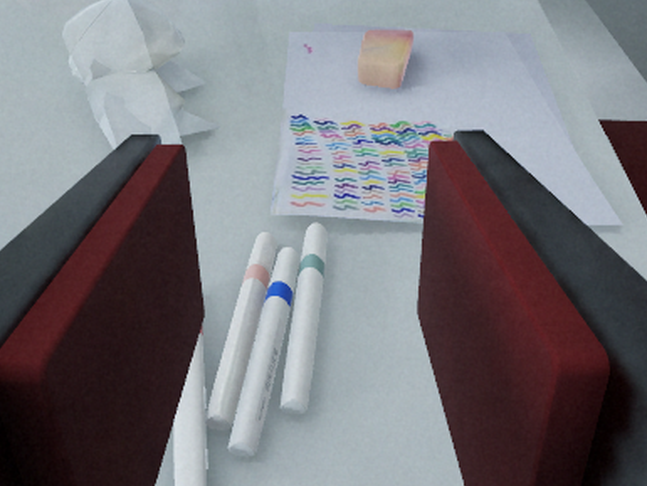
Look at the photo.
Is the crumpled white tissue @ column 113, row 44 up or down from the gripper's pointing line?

down

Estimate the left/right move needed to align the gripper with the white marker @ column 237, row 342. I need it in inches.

1.5 inches left

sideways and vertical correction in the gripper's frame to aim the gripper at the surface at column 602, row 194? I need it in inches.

7.4 inches right, 4.6 inches down

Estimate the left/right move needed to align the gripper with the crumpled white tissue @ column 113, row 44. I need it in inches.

5.9 inches left

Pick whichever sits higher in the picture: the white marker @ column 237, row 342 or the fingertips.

the fingertips

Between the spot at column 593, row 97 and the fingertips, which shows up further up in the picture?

the spot at column 593, row 97

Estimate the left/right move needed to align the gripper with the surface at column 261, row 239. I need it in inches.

1.2 inches left

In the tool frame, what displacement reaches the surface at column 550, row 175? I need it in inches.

6.4 inches right, 4.4 inches down, 12.9 inches forward

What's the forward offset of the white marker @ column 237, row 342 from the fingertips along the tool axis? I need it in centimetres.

17.6 centimetres

